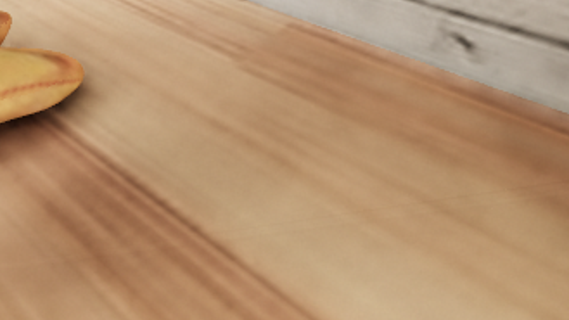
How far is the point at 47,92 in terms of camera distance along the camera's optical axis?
0.100 m

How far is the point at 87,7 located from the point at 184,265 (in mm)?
84

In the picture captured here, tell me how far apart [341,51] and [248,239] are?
4.6cm

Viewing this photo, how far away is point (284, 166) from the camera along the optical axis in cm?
9.0

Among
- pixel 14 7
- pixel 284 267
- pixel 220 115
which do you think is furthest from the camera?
pixel 14 7

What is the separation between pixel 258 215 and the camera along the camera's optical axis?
8.5 cm

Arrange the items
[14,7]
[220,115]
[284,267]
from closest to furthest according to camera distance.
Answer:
[284,267] → [220,115] → [14,7]

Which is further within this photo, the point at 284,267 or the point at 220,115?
the point at 220,115

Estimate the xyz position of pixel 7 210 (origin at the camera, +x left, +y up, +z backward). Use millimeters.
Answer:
(47, -9, -92)

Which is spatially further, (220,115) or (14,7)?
(14,7)

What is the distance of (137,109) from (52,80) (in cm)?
1.7

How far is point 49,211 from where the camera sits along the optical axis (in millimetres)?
91

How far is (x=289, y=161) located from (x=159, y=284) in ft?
0.093

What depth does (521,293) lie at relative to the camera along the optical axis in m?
0.072

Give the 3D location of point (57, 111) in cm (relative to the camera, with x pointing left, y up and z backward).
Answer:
(4.6, 1.0, -10.8)

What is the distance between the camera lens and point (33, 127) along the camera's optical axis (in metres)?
0.106

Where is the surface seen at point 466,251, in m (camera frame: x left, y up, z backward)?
(-0.024, -0.012, -0.076)

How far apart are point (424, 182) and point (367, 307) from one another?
0.073 ft

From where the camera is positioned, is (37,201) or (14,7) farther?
(14,7)

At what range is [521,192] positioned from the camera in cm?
8.1

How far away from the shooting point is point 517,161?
85 millimetres

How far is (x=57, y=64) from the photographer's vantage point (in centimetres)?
10.4
